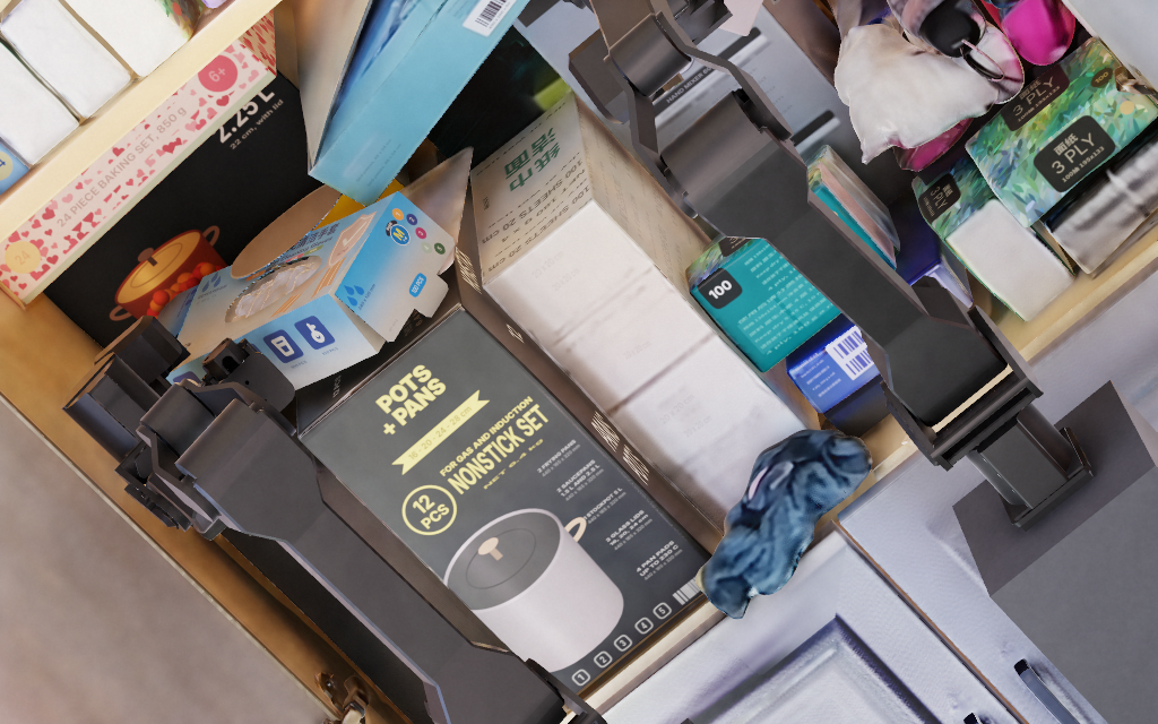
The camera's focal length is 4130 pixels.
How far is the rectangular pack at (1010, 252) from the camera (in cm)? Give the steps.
True span ≈ 14.0 cm
Edge pixels: (935, 177), (1055, 297)
Apparent span = √((1055 − 935)² + (297 − 177)²) = 170 px
Distance = focal length × true span / apparent span = 4130 × 14.0 / 170 = 340.1 cm
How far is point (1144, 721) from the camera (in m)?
2.780
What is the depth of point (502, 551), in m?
3.226
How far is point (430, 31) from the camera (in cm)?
315.8
